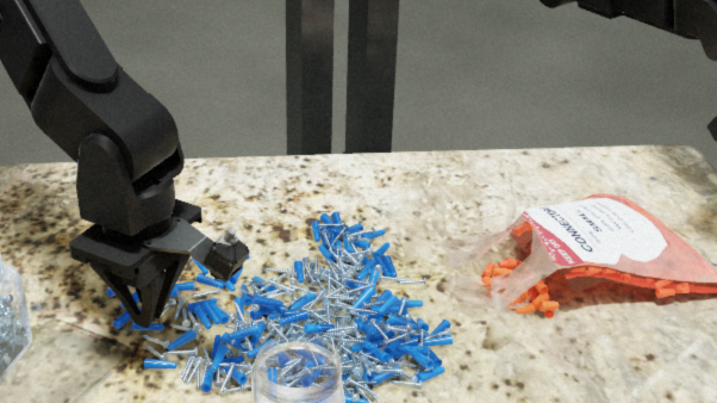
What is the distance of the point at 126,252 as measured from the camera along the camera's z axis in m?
0.836

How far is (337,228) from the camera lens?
43.33 inches

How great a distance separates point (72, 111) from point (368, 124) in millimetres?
749

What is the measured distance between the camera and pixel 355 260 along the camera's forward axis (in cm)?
104.0

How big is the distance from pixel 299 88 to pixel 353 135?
145mm

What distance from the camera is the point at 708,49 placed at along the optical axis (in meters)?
1.069

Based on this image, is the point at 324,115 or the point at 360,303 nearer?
the point at 360,303

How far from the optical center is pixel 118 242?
0.847 metres

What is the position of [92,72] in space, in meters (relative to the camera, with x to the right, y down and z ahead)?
(-0.204, -0.099, 0.796)

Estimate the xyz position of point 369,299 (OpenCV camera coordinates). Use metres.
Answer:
(0.011, 0.093, 0.986)

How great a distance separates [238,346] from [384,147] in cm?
65.9

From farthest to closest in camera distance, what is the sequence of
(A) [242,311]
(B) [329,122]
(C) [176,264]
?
(B) [329,122] > (A) [242,311] > (C) [176,264]

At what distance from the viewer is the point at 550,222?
1.005 metres

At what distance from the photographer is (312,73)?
1434 mm

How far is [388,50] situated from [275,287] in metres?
0.549

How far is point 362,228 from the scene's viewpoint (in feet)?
3.611

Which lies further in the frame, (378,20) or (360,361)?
(378,20)

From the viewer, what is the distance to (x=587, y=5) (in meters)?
1.262

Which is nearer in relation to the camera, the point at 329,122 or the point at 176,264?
the point at 176,264

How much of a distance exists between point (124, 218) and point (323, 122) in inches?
27.21

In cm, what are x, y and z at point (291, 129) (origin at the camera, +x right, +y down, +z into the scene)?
(-9.9, -10.6, 152.9)

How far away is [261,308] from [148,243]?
0.532 ft

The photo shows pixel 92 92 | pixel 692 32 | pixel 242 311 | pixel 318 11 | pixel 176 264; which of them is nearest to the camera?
pixel 92 92
